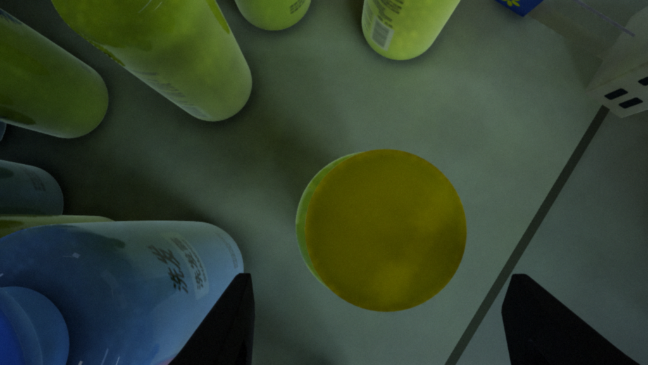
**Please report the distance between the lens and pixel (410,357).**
0.307 m from the camera.

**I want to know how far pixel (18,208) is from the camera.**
0.264 m.

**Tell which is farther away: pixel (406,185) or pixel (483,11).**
Probably pixel (483,11).

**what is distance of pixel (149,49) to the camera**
0.179 m from the camera.

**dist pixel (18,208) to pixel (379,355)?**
The distance is about 0.220 m.

